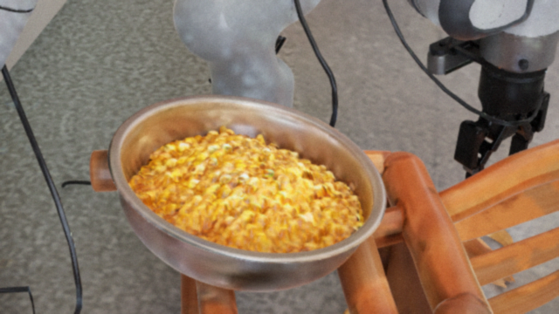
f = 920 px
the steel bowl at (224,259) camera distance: 67.5 cm
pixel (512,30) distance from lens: 103.3 cm
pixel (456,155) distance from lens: 113.5 cm
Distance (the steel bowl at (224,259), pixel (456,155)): 53.2 cm
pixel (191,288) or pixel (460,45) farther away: pixel (460,45)
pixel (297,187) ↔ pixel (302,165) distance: 3.4 cm
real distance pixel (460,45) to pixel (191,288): 44.9 cm
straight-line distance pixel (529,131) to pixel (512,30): 19.1 cm
